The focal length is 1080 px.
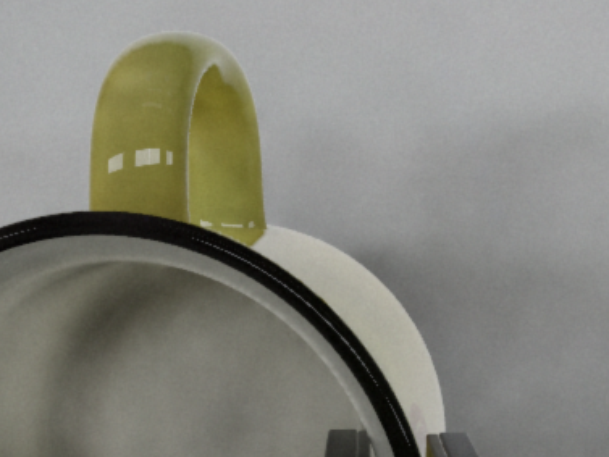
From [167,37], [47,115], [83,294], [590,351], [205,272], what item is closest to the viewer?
[205,272]

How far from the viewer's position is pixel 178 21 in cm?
27.4

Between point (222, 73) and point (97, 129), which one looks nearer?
point (97, 129)

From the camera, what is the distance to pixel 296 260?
19.2cm

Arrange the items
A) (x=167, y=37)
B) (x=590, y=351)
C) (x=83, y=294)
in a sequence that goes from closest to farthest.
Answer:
(x=167, y=37), (x=83, y=294), (x=590, y=351)

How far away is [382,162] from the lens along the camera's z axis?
266mm

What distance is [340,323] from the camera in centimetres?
14.8

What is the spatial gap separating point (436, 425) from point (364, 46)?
101mm

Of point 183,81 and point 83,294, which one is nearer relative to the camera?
point 183,81

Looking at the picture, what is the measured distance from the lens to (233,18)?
272 millimetres

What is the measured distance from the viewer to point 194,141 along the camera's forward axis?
0.699 feet

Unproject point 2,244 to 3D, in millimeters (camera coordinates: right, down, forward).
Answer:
(-43, 2, 157)

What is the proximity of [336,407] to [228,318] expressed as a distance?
3.0cm

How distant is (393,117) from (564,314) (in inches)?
2.51

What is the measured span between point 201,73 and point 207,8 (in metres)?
0.104

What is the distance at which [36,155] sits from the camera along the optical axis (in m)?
0.283

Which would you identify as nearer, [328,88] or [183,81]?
[183,81]

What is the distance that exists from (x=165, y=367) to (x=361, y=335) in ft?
0.230

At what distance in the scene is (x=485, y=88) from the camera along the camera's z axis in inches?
10.27

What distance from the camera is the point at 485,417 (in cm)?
26.4

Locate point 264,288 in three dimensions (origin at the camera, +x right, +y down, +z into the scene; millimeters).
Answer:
(-6, 8, 151)

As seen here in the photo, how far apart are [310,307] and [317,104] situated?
12.7 cm

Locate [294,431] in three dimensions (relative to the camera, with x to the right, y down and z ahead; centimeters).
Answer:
(-0.2, 4.3, 22.8)
